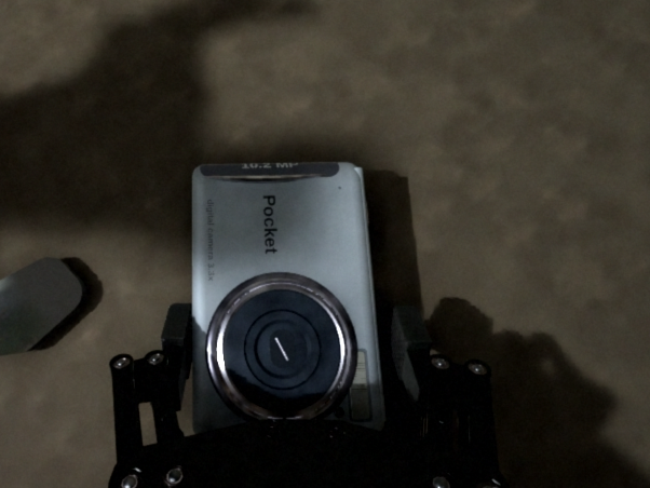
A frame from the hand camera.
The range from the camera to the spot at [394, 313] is 7 in.
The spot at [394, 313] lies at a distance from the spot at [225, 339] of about 2 in.
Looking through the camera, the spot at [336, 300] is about 7 in away.
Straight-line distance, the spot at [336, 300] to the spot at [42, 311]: 4 in.
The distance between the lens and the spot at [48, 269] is 7 in.
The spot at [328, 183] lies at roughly 7 in from the camera.
